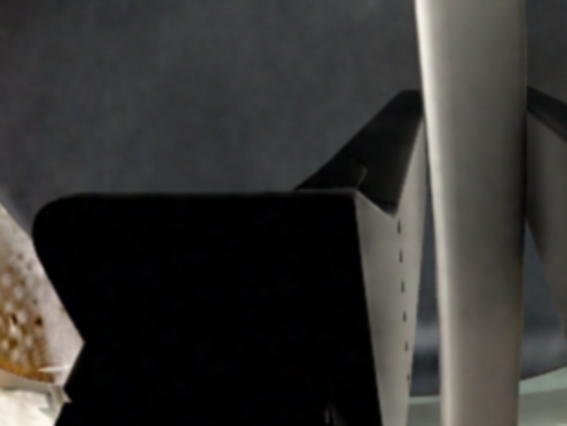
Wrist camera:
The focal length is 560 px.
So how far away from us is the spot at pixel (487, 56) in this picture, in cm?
The spot at pixel (487, 56) sits about 8.0 cm away.
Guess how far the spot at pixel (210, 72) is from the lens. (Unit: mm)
About 261 mm from the camera.
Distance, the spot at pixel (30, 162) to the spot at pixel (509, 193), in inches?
Around 7.9 in.
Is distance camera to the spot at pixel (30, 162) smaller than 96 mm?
No
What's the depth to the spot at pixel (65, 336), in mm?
Depth: 398 mm.
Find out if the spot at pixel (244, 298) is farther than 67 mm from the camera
No
